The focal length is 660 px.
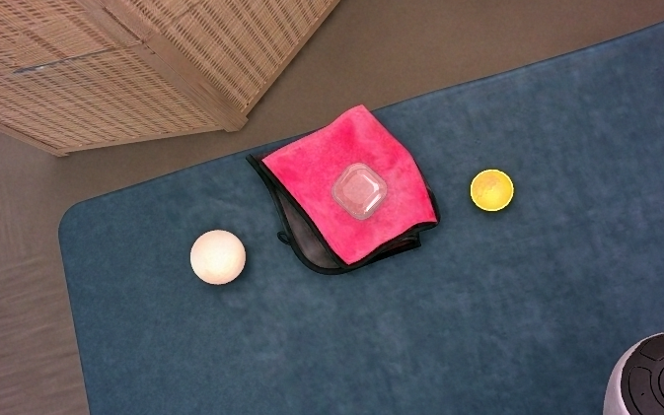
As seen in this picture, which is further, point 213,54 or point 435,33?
point 435,33

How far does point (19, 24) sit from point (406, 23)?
34.52 inches

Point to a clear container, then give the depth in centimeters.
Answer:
(361,193), 72.0 centimeters

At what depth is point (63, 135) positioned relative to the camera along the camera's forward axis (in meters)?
1.588

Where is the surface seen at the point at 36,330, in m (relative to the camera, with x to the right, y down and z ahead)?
(-0.737, 0.308, 1.664)

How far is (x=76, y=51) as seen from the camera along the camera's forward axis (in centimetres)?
116.4

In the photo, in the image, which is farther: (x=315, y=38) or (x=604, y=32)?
(x=315, y=38)

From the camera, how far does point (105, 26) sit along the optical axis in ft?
3.522

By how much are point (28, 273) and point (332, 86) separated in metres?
0.908

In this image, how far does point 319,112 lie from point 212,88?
295mm

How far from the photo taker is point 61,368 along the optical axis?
163.3 centimetres

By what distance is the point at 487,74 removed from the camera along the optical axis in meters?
1.530

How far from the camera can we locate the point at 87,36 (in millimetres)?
1114

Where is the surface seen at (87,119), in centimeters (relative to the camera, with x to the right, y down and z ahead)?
(-54.9, -19.7, 149.6)

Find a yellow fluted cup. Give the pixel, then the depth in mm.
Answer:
[495, 190], 745 mm

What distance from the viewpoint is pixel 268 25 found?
143.5cm

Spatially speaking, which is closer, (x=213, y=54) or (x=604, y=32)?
(x=213, y=54)

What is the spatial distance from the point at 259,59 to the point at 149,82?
0.283m

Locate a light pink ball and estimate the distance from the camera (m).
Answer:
[211, 247], 0.742 m

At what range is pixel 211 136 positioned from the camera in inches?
65.07
